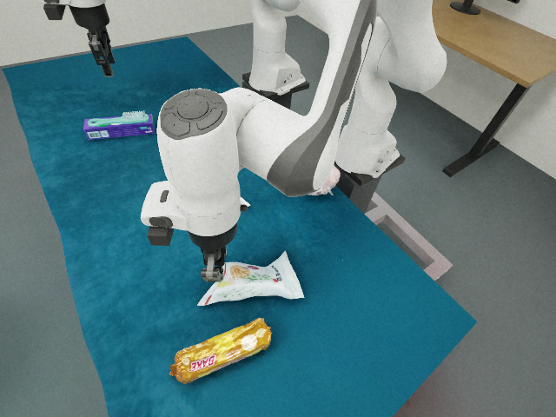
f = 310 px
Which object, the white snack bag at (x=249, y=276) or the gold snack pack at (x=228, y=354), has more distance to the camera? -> the white snack bag
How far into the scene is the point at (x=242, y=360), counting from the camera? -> roughly 61.0 cm
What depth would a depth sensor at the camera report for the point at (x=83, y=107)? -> roughly 106.2 cm
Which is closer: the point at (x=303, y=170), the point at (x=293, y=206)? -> the point at (x=303, y=170)
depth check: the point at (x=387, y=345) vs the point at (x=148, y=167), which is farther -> the point at (x=148, y=167)
